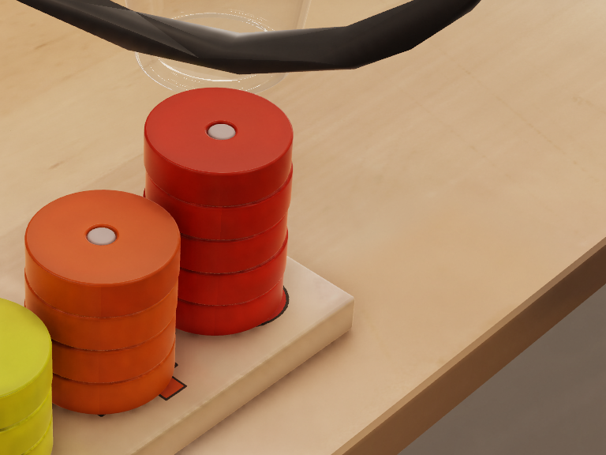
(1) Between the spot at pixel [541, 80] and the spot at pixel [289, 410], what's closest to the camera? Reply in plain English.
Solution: The closer one is the spot at pixel [289, 410].
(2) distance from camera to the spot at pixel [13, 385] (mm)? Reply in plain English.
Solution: Around 447 millimetres.
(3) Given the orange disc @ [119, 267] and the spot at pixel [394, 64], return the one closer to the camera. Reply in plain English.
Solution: Closer: the orange disc @ [119, 267]
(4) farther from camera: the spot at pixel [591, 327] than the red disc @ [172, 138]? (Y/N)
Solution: Y
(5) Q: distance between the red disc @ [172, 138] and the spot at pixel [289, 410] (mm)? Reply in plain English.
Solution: ~77 millimetres
